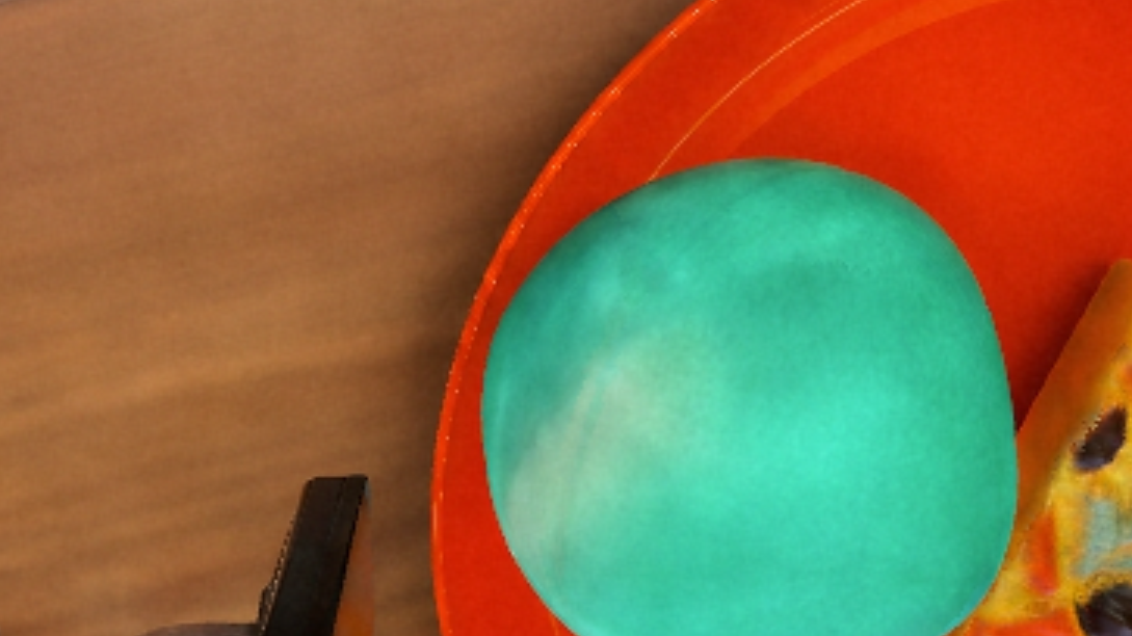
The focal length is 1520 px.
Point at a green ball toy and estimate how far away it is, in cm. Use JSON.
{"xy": [690, 394], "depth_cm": 15.8}
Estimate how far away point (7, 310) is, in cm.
21.9
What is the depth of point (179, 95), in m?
0.208
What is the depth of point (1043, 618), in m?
0.208
